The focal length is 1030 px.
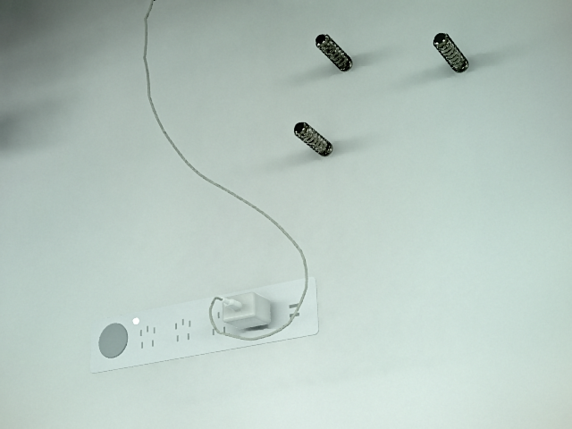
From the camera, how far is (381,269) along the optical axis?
954mm

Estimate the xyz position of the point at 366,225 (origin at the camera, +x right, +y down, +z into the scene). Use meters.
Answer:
(0.076, 0.011, 0.975)

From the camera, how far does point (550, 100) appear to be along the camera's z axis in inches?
36.46

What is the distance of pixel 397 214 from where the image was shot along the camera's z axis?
0.964 m

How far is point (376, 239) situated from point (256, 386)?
179mm

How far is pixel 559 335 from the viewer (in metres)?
0.857

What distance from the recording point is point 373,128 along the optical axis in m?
1.005

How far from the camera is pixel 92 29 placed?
1235 millimetres

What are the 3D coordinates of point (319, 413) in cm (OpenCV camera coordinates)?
(3.0, 18.1, 93.9)

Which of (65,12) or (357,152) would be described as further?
(65,12)

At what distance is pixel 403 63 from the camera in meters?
1.012

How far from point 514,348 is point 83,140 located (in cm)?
56.3

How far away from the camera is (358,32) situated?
1049 millimetres

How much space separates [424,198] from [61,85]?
50.2cm

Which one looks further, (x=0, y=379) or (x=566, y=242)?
(x=0, y=379)

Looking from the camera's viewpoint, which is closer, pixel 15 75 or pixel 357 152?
pixel 357 152

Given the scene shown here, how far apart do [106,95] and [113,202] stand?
13.7 centimetres
